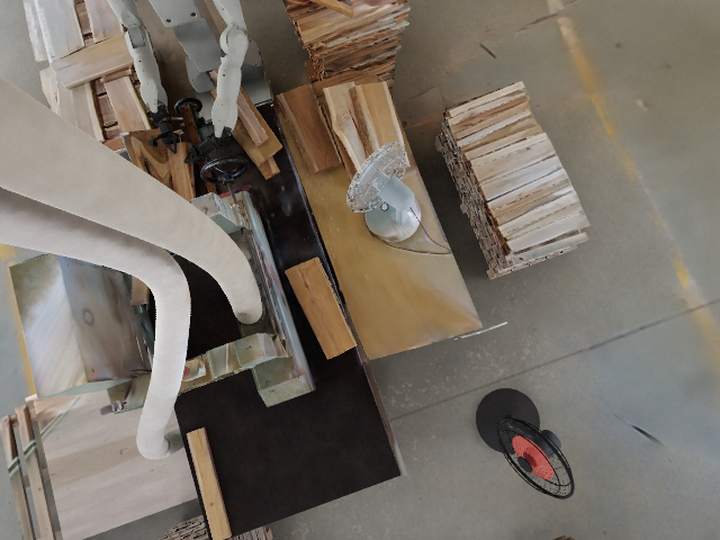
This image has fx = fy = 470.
[INFO] farthest of the fan near [394, 197] and the brown plank near [309, 291]: brown plank
[INFO] the narrow tan plank near [206, 478] z-depth (feet): 6.8
[INFO] lens-to-point [392, 264] distance (feet): 7.4
[INFO] closer one (point [305, 219], point [252, 56]): point [305, 219]
[INFO] point [131, 448] vs point [432, 299] depth delta (feet): 2.2
[INFO] camera-nearest of point [307, 174] and point [530, 182]: point [307, 174]
[INFO] Euclidean point [252, 56]–the narrow tan plank near [206, 478] (feet): 8.3
